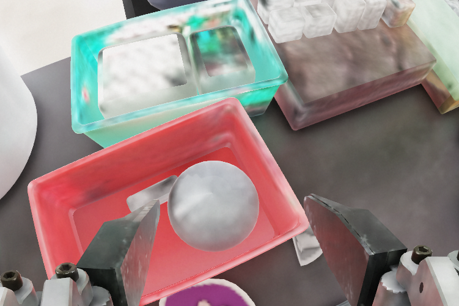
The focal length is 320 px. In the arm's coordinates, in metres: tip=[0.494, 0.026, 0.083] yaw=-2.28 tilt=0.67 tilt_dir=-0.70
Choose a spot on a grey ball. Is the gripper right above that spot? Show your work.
Grey ball: pixel (219, 219)
Spot straight below the gripper: (230, 219)
Gap right in the picture ≈ -0.006 m
Gap up in the picture ≈ 0.000 m
Picture right, in the arm's axes = (cos(yaw), sin(yaw)) = (cos(-2.28), sin(-2.28)) = (-0.651, -0.759)
Picture up, in the arm's axes = (-sin(yaw), cos(yaw)) = (0.759, -0.651)
Move = gap right × picture right + gap up × picture up = -0.006 × (-0.651, -0.759) + 0.000 × (0.759, -0.651) = (0.004, 0.005) m
New position = tip + move = (0.494, 0.026) + (0.004, 0.005) = (0.498, 0.031) m
Distance to move = √(0.004² + 0.005²) = 0.006 m
Lined up (within 0.02 m)? 0.006 < 0.02, so yes
